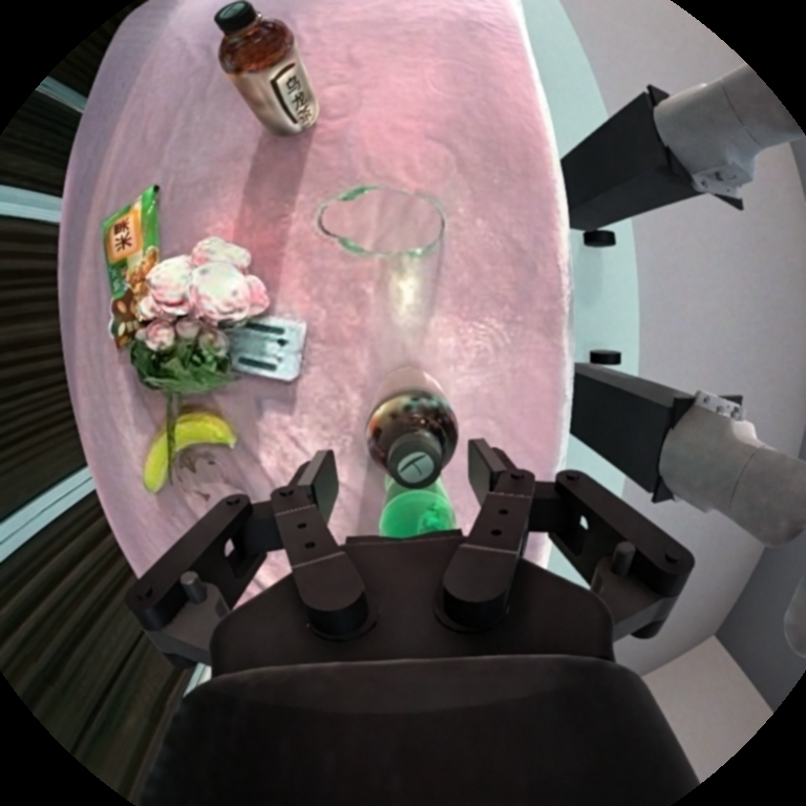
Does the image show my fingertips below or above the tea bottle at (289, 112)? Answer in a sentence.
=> The fingertips appear below the tea bottle at (289, 112) in the image.
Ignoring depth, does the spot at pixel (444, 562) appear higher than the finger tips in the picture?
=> No.
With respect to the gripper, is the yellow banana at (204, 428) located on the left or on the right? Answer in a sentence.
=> Relative to the gripper, the yellow banana at (204, 428) is on the left.
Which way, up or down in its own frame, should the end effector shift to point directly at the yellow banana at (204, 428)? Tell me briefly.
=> You'd move down.
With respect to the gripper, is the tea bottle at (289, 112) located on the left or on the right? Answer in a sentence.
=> Relative to the gripper, the tea bottle at (289, 112) is on the left.
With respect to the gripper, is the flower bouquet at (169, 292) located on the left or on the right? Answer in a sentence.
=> Relative to the gripper, the flower bouquet is on the left.
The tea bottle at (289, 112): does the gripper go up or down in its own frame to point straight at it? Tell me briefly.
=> Shift up.
